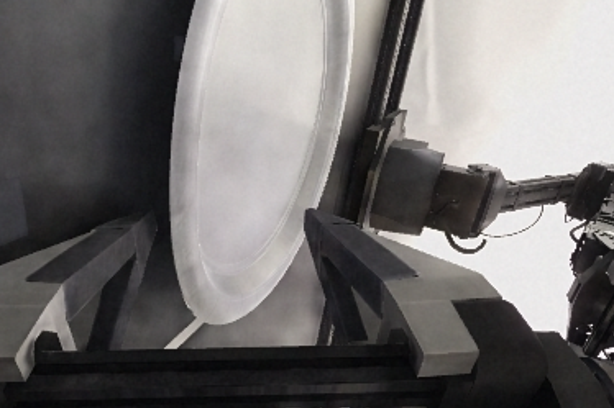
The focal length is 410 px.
Centering the tool tip on pixel (419, 213) calls for a sideways translation of twenty-three centimetres to the right.
The gap between the jaw tips and the white plate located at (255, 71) is about ten centimetres.
The TCP must translate sideways to align with pixel (304, 294), by eight centimetres to the right.
The fingertips would draw even with pixel (240, 217) after a forward move of eight centimetres.
